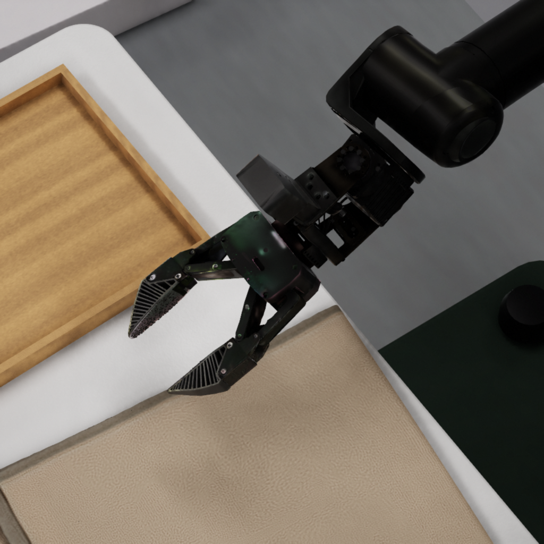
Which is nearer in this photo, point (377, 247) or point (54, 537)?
point (54, 537)

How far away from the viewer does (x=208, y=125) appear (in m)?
2.938

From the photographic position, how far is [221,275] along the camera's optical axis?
1.766 meters

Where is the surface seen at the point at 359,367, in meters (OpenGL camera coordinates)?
(0.081, -0.089, -1.837)

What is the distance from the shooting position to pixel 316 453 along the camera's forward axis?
1.799m

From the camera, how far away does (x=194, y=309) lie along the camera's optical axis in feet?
6.181

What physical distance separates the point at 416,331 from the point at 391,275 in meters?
0.422

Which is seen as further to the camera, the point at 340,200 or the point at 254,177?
the point at 340,200

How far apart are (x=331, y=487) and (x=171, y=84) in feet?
4.265

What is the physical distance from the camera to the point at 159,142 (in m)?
1.980

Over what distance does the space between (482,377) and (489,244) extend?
0.506 m

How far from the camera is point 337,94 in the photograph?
1736 mm

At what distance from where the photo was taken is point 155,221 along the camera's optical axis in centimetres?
192.4

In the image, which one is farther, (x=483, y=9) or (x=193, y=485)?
(x=483, y=9)

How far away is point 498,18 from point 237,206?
33.6 centimetres

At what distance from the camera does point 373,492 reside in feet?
5.843

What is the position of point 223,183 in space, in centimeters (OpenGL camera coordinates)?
(-4.8, 8.8, -195.7)
